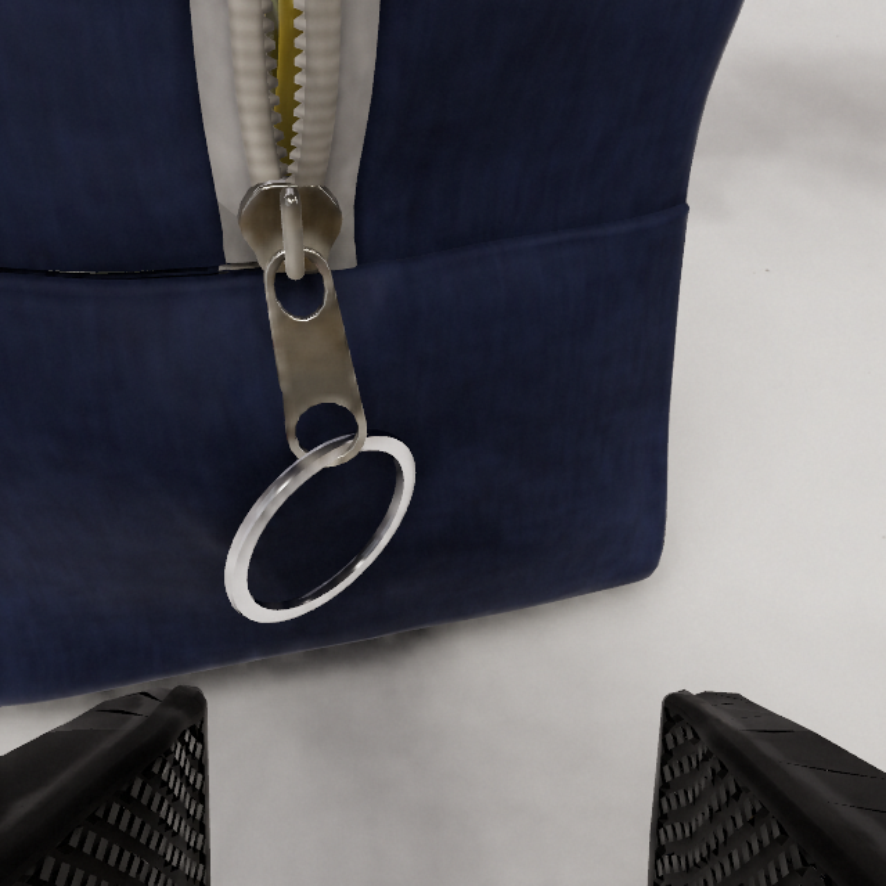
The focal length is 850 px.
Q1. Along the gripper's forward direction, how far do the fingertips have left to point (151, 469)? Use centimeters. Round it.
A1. About 3 centimeters

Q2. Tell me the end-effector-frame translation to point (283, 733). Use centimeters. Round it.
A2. Left: 3 centimeters, down: 4 centimeters, forward: 8 centimeters

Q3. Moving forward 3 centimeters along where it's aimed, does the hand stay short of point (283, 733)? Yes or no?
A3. Yes

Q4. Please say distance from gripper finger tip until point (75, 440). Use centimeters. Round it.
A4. About 6 centimeters

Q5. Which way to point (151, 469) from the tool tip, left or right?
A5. Left

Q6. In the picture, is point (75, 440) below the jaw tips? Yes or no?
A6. No

